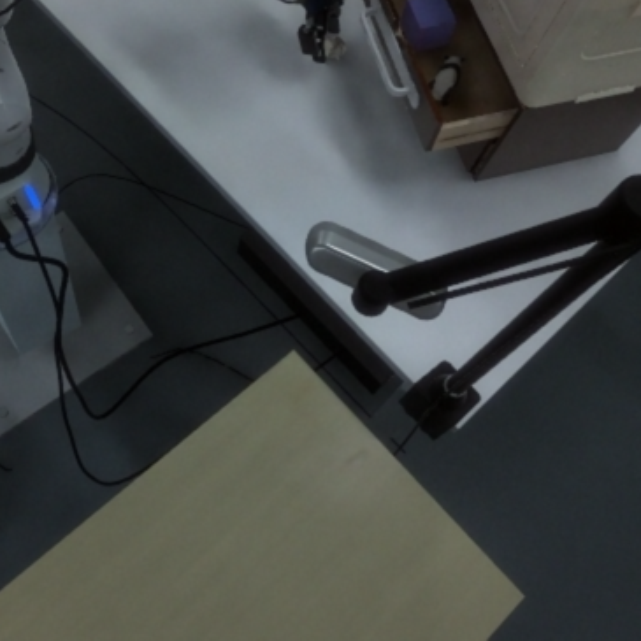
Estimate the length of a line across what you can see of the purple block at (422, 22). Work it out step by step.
Physical size ~ 8.1 cm
Opposite edges: (402, 28), (453, 15)
Size in the image = sqrt((453 - 402)**2 + (28 - 15)**2) = 53 px
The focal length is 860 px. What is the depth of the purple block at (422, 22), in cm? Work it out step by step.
Depth = focal length * physical size / size in the image = 860 * 8.1 / 53 = 131.4 cm
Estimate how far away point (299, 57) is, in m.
1.49
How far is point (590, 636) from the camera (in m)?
1.80
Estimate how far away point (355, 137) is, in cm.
142.1
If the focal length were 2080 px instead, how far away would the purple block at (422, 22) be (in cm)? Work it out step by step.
Depth = focal length * physical size / size in the image = 2080 * 8.1 / 53 = 317.9 cm
